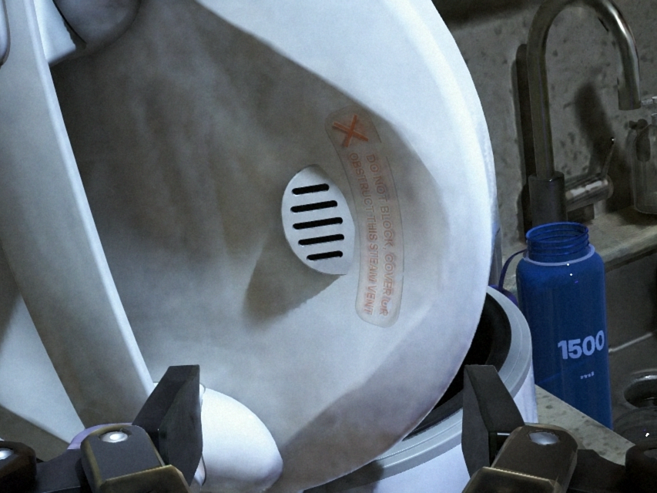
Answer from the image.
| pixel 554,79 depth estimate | 1.115 metres |
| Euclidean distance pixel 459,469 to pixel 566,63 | 0.871 metres |
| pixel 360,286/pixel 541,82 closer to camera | Pixel 360,286 |
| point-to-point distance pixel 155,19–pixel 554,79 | 0.971 metres |
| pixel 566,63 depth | 1.117 metres |
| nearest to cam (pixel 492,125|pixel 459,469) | Pixel 459,469 |
